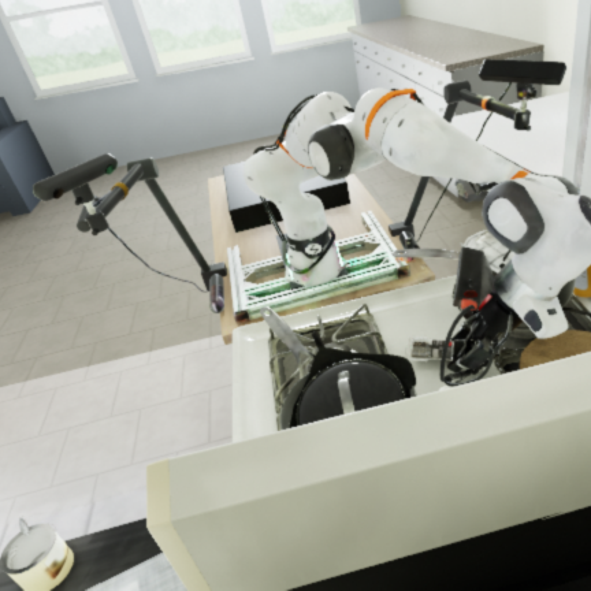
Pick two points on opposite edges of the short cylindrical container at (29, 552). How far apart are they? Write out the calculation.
Actual size ≈ 10.9 cm
Edge pixels: (8, 542), (68, 572)
Size in the image = sqrt((68 - 8)^2 + (572 - 542)^2) = 67 px
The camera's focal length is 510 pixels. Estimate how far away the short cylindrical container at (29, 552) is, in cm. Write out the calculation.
Distance = focal length * actual size / size in the image = 510 * 10.9 / 67 = 83.0 cm
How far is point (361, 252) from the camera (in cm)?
162.5
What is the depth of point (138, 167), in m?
1.17
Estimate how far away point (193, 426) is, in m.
2.12
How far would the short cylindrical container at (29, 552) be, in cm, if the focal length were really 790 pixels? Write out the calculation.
Distance = focal length * actual size / size in the image = 790 * 10.9 / 67 = 128.5 cm
